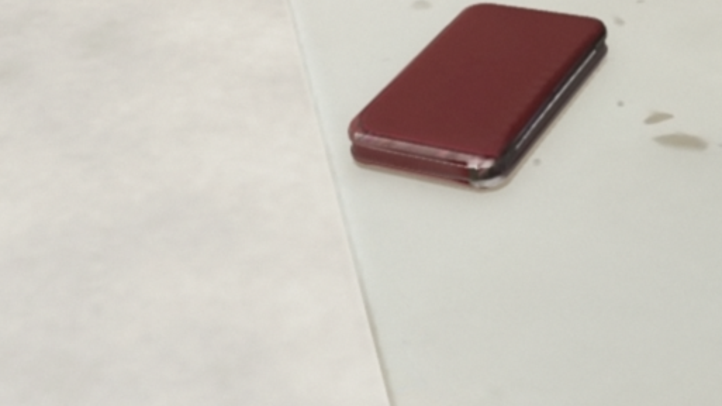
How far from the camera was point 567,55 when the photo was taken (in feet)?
2.490

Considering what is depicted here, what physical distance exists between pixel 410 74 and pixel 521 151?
0.078 m

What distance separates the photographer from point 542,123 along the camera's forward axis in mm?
731

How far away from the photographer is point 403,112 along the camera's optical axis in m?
0.723

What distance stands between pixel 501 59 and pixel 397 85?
0.057 m

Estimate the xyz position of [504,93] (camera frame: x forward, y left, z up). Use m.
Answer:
(0.731, -0.072, 0.054)

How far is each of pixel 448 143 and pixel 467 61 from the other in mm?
81

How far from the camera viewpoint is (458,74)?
0.751 meters

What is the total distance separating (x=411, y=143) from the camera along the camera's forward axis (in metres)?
0.701

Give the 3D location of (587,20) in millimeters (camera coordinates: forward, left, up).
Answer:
(790, -122, 98)

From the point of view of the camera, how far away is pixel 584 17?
79.3cm

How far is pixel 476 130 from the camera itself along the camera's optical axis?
0.704 metres

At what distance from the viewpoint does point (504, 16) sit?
80.1 cm
